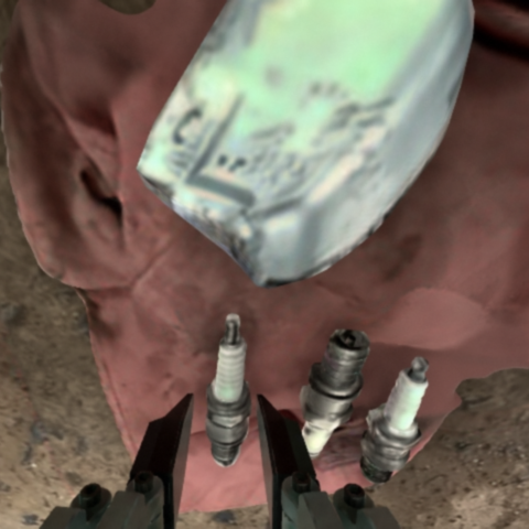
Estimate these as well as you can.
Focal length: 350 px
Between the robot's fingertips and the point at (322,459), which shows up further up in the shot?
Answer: The robot's fingertips
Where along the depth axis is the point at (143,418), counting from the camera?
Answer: 17.2 cm
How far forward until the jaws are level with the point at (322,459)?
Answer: 1.4 cm
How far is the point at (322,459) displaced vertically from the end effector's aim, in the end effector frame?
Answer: 4.0 cm down
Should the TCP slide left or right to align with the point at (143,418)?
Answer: Left
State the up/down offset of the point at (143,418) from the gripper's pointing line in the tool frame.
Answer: 1.5 cm down
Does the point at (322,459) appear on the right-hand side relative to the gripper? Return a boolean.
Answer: True
